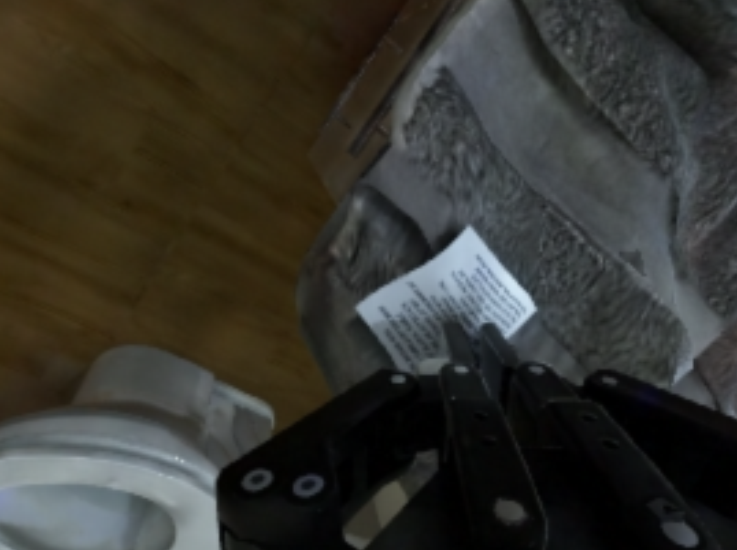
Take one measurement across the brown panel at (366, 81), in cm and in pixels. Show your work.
Physical span ≈ 29.6 cm
Opposite edges: (312, 162), (413, 13)
Span in pixels = √((413 - 312)² + (162 - 13)²) = 180 px
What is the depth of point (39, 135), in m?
0.871
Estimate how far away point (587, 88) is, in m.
0.180
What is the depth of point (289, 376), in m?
1.205
